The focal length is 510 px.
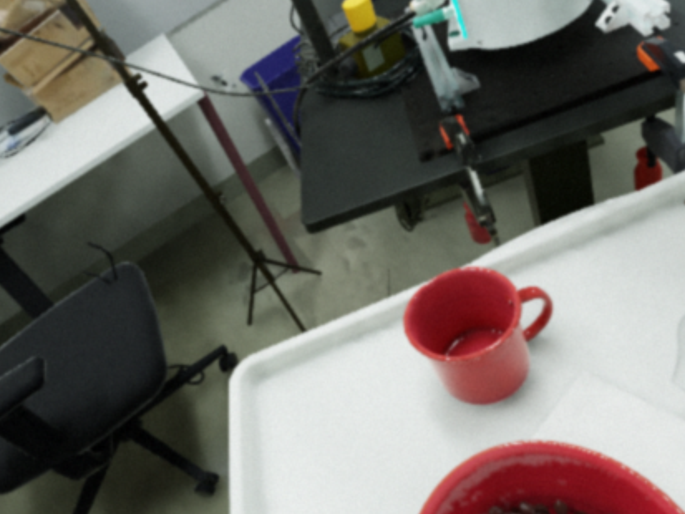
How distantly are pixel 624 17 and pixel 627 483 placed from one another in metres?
0.51

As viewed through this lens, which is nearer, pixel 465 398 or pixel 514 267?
pixel 465 398

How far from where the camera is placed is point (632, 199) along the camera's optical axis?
0.48m

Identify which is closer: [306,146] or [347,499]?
[347,499]

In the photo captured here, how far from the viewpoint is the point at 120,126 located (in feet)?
4.43

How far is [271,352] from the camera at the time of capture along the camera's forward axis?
52.5 cm

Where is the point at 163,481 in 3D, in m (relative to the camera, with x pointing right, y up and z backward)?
(-0.506, -0.634, -1.427)

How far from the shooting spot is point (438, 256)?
1.59 metres

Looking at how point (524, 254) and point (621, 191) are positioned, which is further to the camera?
point (621, 191)

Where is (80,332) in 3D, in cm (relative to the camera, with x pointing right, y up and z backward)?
(-64.9, -18.7, -125.3)

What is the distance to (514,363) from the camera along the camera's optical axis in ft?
1.29

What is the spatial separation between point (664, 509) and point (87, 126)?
1600 mm

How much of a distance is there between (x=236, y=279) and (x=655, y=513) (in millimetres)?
1753

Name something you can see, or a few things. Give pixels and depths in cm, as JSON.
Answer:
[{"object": "red mug", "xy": [458, 310], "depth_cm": 45.6}]

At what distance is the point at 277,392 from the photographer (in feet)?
1.70

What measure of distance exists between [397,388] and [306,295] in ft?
4.14

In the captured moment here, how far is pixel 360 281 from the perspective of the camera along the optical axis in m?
1.66

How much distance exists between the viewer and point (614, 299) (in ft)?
1.45
